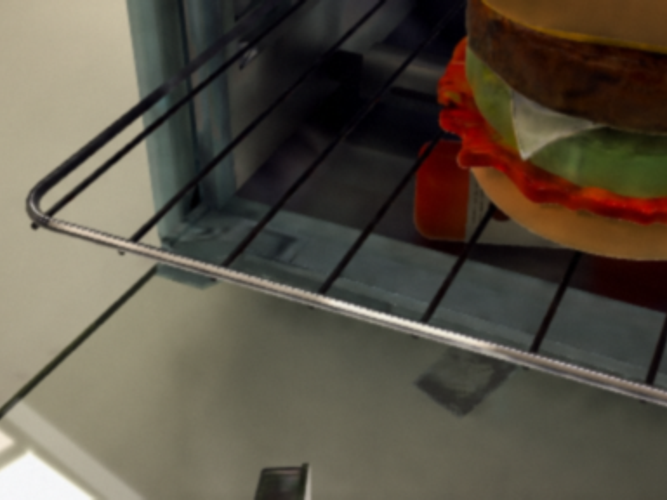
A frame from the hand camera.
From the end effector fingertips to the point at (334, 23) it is 0.211 m.
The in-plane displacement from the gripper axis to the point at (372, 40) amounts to 0.033 m to the left and 0.063 m up.
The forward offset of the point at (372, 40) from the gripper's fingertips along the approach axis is 0.228 m.
